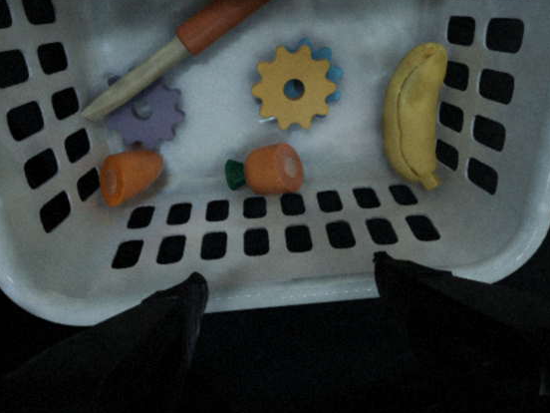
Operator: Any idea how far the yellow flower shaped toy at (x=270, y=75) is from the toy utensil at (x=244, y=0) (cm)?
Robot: 4 centimetres
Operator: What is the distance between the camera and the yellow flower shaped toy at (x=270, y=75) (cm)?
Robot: 25 centimetres
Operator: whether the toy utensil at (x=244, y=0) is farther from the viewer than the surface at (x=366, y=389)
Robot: no
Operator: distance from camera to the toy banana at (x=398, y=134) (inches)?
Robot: 10 inches
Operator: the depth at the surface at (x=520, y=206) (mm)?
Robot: 206 millimetres
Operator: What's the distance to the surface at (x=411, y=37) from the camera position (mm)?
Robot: 262 millimetres
